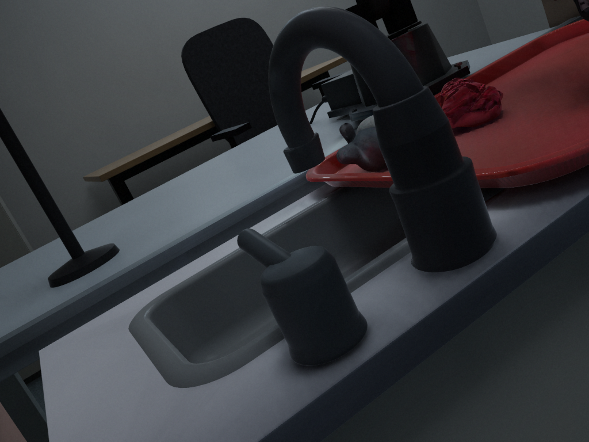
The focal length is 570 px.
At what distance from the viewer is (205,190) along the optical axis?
748 millimetres

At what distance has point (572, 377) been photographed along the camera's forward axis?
0.30 meters

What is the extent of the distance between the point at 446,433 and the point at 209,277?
9.01 inches

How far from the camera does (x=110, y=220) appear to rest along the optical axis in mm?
874

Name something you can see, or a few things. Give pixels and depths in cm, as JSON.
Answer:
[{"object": "tap knob", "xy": [312, 304], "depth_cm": 24.0}, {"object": "crumpled red ball", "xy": [478, 103], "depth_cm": 46.4}]

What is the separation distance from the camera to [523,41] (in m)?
0.76

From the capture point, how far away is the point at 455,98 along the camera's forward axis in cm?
47.2

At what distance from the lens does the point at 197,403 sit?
26.3cm

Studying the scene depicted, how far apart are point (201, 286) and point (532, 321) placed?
24.4 cm

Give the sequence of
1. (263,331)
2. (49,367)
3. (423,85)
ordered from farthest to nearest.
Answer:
(423,85) → (263,331) → (49,367)

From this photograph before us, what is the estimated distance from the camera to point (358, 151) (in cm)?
47.3

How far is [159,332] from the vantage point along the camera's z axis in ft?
1.19

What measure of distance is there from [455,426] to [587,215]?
12.5cm

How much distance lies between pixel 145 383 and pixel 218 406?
2.86 inches

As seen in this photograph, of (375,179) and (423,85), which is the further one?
(423,85)

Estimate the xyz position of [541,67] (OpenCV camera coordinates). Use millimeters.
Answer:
(255, -159, 588)

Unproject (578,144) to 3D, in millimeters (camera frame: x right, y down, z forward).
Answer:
(148, -40, 297)

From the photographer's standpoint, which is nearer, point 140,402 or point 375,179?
point 140,402
